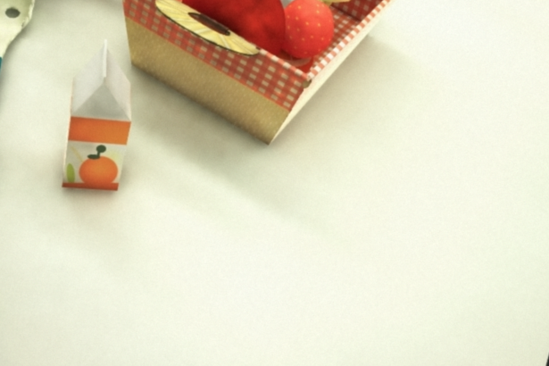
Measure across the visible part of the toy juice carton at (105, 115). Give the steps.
Real span: about 4.1 cm
Edge pixels: (68, 111), (131, 119)
Apparent span = sqrt((131 - 68)^2 + (119 - 111)^2) = 64 px
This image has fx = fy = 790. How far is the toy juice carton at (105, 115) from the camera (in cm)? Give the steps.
Distance = focal length * real span / apparent span = 790 * 4.1 / 64 = 50.6 cm
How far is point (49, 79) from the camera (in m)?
0.638
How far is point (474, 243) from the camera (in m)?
0.633
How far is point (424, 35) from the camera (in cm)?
84.1
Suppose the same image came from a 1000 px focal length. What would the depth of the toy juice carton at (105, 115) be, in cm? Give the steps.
Distance = focal length * real span / apparent span = 1000 * 4.1 / 64 = 64.1 cm
